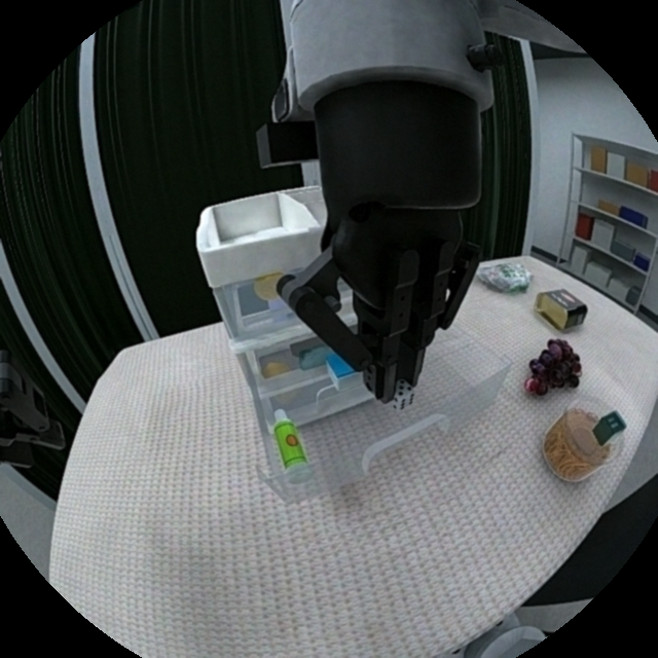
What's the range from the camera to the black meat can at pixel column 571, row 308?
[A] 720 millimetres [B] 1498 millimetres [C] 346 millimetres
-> [C]
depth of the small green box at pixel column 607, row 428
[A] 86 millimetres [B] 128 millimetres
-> [B]
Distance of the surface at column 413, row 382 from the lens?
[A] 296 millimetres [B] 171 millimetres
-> [B]
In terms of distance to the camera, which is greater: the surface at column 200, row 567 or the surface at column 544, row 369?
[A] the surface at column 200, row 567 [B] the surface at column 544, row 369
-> [B]
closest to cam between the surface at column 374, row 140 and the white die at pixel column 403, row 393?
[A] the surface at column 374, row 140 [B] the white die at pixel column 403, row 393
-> [A]
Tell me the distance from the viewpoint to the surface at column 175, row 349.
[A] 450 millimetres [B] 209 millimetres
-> [A]
